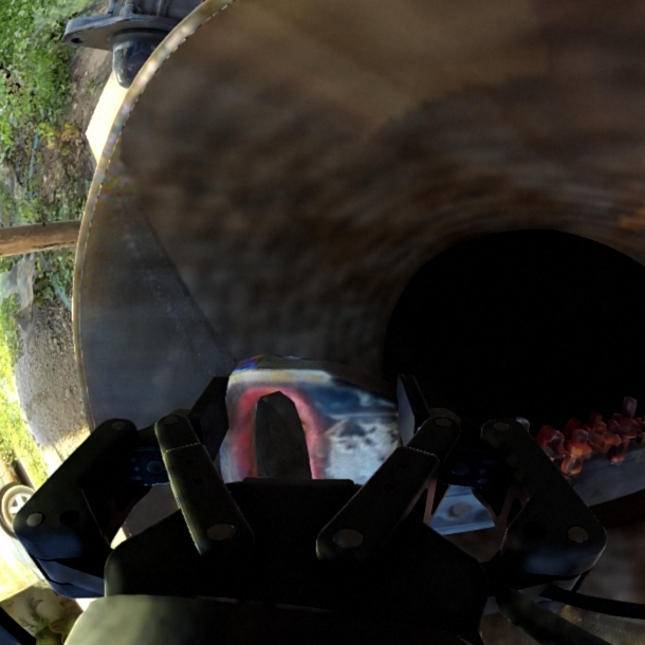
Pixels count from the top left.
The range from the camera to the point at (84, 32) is 269 mm.
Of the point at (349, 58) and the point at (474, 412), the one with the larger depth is the point at (474, 412).
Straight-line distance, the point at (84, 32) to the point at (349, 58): 420 mm.
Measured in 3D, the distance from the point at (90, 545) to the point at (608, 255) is 285 mm.
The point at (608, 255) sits 190 mm from the camera.
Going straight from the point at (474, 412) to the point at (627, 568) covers 193 mm.
